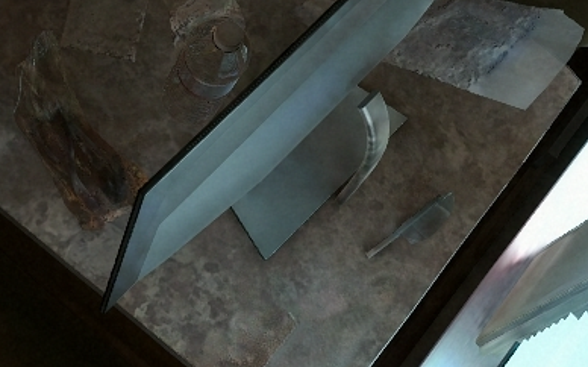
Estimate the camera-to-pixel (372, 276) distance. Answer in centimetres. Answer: 178cm
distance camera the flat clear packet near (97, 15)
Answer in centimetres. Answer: 177cm
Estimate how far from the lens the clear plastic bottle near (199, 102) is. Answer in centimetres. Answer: 169cm
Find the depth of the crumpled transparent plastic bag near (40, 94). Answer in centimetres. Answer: 169cm
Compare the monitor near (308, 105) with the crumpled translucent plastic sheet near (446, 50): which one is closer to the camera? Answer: The monitor
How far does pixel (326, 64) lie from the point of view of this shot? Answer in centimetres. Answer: 151cm
